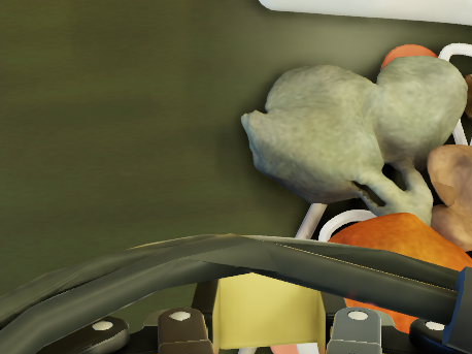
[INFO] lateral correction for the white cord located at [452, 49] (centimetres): right 10.9
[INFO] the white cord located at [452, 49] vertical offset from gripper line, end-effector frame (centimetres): up 8.2
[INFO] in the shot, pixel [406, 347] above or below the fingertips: below
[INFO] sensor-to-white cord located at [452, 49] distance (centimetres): 36.3
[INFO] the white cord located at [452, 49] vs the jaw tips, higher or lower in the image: higher
